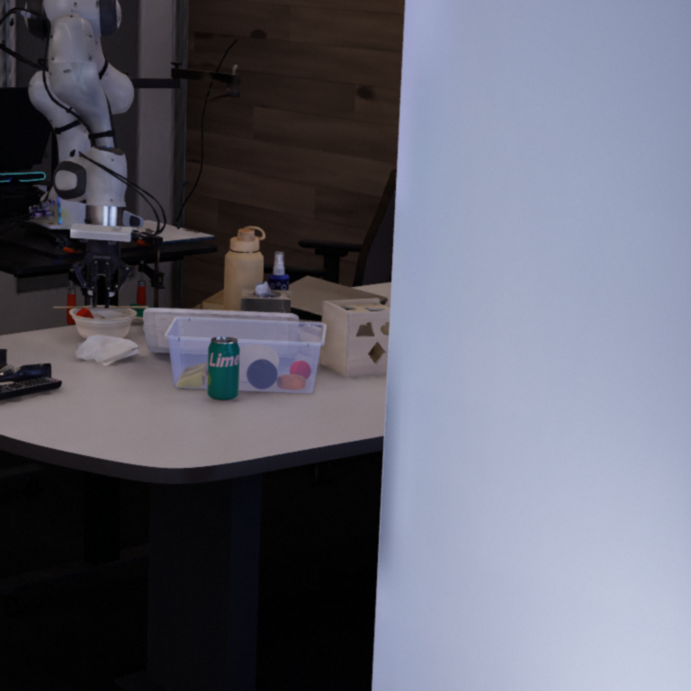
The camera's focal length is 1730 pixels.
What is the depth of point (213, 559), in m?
3.670
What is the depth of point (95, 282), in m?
3.853
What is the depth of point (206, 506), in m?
3.667
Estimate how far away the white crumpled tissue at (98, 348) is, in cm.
376.4
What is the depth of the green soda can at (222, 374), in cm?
354.0
